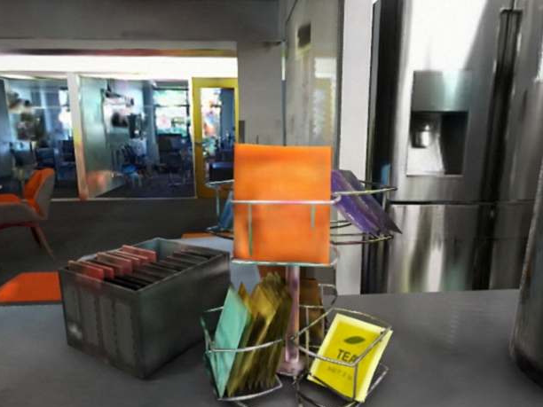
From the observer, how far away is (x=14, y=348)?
386mm

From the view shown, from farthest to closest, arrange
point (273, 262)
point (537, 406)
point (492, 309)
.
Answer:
point (492, 309)
point (537, 406)
point (273, 262)

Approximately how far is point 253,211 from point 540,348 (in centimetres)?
27.3

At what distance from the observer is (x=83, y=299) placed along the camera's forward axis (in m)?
0.360

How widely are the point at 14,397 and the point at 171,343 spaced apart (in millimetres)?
132

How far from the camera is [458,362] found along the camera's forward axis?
0.364 m

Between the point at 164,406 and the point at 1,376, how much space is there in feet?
0.538

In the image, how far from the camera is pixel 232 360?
0.296 m

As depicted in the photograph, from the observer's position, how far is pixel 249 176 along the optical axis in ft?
0.866

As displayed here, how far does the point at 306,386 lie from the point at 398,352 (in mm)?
109

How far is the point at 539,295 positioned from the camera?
0.326 m

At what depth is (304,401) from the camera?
1.017 ft

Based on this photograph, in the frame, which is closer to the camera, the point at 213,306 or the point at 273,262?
the point at 273,262

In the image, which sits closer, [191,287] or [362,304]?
[191,287]

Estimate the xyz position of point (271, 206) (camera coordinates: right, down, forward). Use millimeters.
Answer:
(0, 2, 260)

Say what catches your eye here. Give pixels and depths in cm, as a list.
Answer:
- wire rack [297, 365]: 34.7 cm

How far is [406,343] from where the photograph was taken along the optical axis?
39.6 cm

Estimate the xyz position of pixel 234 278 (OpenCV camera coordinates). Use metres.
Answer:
(-0.100, 0.204, 1.026)
